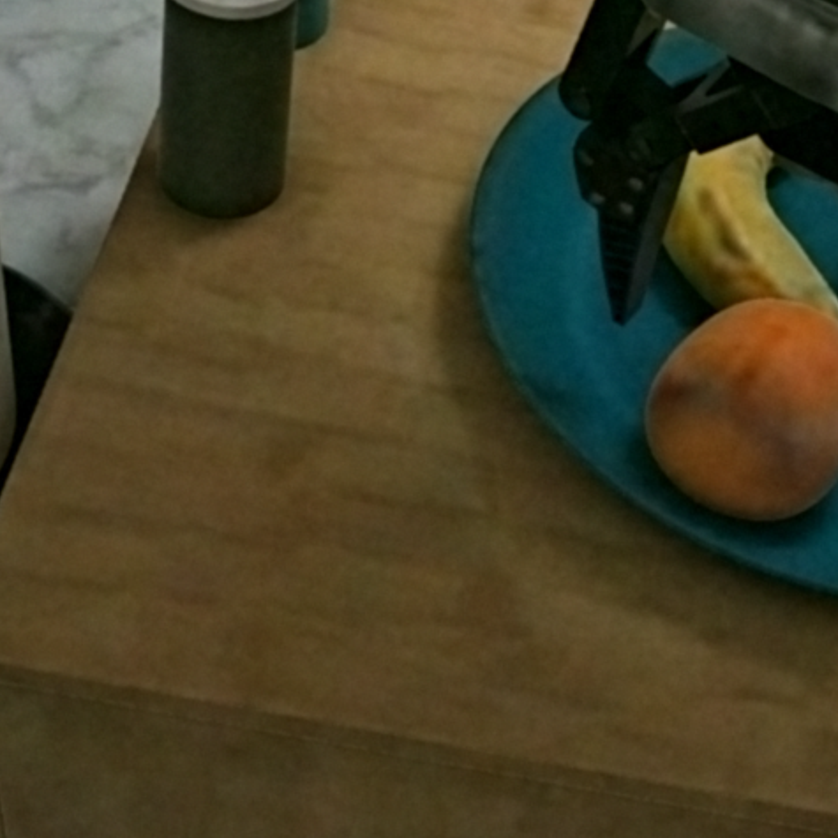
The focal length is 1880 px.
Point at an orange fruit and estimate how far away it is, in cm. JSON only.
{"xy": [771, 457], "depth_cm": 51.9}
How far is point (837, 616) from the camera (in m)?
0.538
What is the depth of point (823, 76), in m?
0.370
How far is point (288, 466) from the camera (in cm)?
53.8
